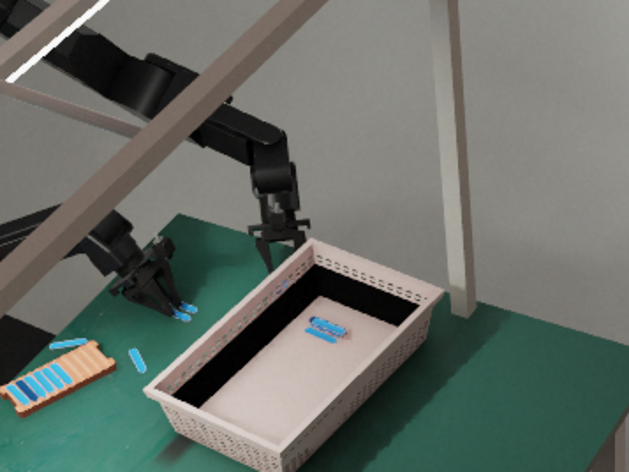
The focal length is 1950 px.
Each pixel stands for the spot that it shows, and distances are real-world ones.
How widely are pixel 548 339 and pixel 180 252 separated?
66.4cm

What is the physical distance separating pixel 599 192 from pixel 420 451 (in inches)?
68.77

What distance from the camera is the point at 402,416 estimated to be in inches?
116.15

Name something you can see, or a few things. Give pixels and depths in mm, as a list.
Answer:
- perforated basket (228, 400): 3012 mm

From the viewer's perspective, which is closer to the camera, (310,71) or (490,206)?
(490,206)

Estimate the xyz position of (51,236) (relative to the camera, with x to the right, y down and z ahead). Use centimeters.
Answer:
(-27.9, 0.1, 207.6)

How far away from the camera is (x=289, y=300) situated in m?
3.131

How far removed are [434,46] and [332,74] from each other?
2.200m

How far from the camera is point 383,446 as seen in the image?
114.32 inches

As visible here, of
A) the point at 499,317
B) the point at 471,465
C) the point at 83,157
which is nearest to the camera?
the point at 471,465

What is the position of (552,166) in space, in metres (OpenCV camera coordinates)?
(0.560, -0.164, 4.605)

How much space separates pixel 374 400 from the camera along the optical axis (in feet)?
9.790

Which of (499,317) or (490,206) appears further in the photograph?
(490,206)

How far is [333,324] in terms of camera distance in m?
3.109

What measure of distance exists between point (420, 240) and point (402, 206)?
13.5cm

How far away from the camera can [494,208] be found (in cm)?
450.0

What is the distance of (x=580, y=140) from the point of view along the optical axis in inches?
184.14

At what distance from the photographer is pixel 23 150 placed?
15.998ft
